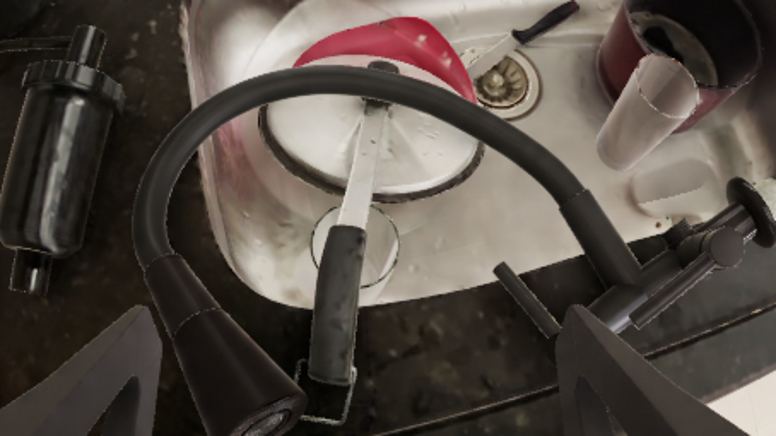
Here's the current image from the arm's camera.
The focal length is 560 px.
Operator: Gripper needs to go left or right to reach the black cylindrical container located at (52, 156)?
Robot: Left for the black cylindrical container located at (52, 156).
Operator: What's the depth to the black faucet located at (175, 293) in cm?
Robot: Roughly 26.8 cm from the viewpoint.
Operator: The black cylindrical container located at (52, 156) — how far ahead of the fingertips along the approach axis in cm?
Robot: Estimated 17.2 cm.
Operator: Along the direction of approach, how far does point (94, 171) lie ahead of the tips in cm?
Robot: Around 19.0 cm to go.
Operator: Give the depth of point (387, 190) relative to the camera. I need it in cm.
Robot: Roughly 41.3 cm from the viewpoint.
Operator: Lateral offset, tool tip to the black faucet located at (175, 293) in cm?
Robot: 9.2 cm left to line up with the black faucet located at (175, 293).
